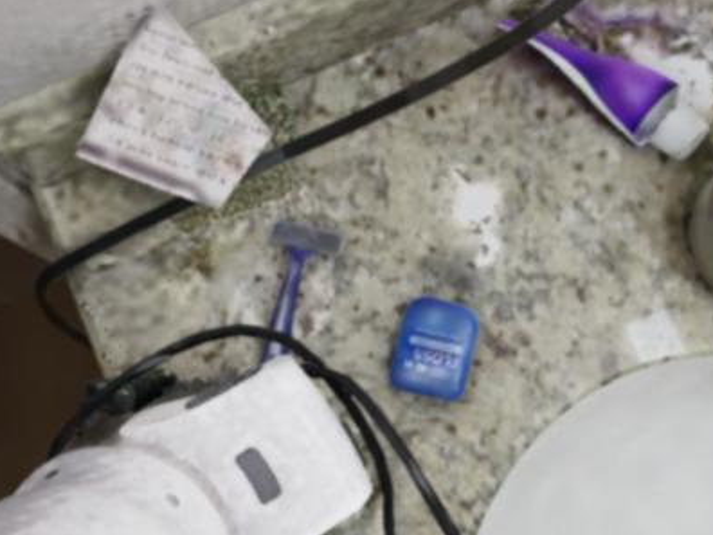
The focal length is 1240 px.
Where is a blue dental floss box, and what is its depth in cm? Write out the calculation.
Pixel: (445, 361)
Opposite edges: (423, 396), (447, 301)
Size in the image = √((447 - 423)² + (396 - 301)²) = 98 px
Actual size ≈ 5.3 cm
Depth = focal length × actual size / size in the image = 1240 × 5.3 / 98 = 67.1 cm
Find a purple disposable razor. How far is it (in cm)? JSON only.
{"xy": [306, 244], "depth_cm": 68.8}
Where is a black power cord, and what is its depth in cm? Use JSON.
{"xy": [182, 114], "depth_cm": 60.5}
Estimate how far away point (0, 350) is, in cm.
162.1
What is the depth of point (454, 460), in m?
0.682
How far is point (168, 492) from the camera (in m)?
0.426
